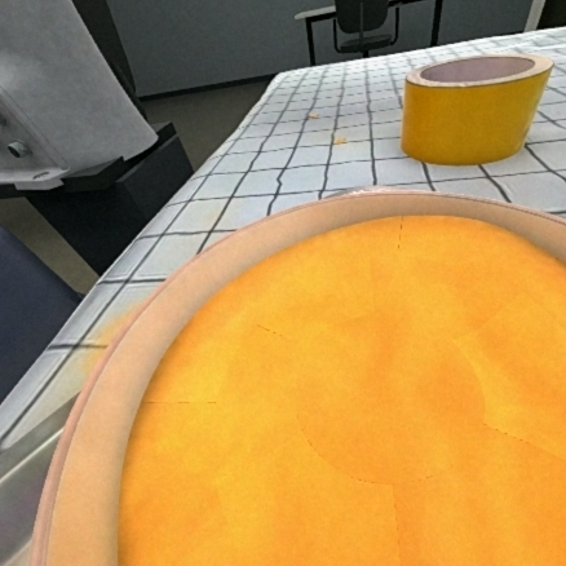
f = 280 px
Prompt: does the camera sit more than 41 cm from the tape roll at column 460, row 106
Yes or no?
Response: No.

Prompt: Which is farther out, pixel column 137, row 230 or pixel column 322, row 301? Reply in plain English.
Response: The more distant is pixel column 137, row 230.

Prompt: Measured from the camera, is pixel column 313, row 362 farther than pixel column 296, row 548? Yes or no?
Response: Yes.

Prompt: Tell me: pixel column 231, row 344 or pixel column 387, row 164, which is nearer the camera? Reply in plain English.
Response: Pixel column 231, row 344 sits closer.

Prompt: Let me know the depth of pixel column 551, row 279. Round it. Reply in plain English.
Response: About 6 cm.

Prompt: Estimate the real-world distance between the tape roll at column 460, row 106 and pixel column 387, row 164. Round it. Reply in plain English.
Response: About 6 cm, straight-line.

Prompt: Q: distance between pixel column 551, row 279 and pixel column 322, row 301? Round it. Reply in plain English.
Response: It comes to 6 cm.

